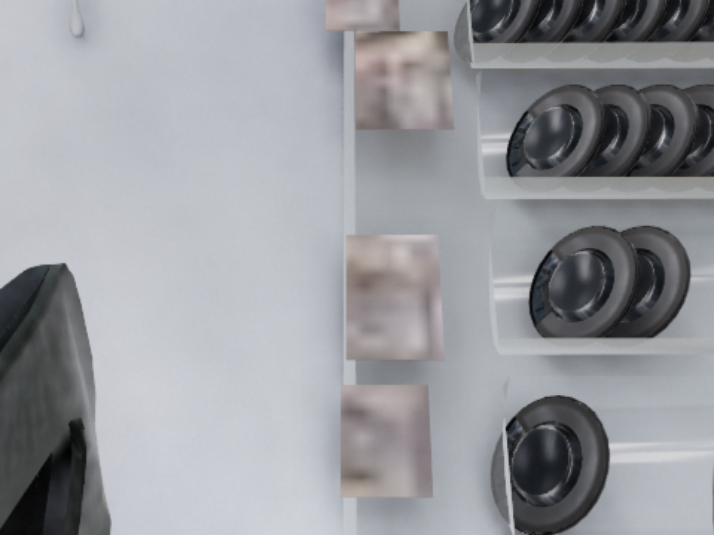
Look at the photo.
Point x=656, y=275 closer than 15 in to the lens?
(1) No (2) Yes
2

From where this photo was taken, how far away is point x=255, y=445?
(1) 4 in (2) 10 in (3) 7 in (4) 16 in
2

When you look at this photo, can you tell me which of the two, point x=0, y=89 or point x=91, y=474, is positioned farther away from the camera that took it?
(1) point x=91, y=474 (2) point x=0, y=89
2

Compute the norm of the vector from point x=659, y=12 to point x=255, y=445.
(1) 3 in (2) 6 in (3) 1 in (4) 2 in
2

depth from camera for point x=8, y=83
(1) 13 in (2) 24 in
1

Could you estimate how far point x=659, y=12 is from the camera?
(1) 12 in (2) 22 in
1

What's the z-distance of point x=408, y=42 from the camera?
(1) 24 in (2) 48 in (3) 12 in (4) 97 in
3

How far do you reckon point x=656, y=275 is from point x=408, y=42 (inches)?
4 in

